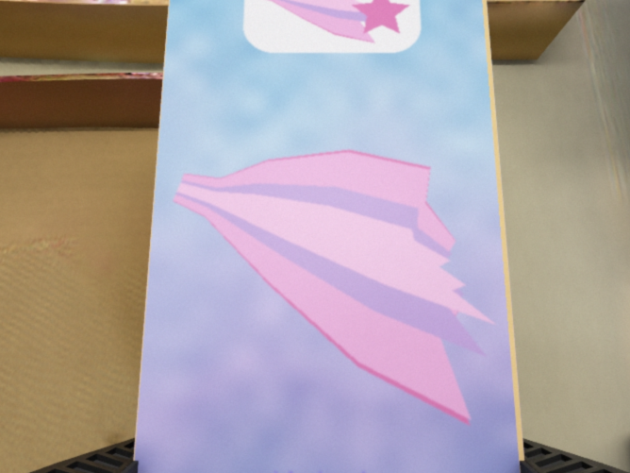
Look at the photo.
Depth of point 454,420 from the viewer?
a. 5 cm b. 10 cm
b
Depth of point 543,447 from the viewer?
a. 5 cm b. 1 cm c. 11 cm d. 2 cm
c
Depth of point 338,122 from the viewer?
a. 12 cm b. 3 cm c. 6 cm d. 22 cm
a
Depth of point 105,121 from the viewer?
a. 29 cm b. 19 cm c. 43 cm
a
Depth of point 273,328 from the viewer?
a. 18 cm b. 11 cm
b
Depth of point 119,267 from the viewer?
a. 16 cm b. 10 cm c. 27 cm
c
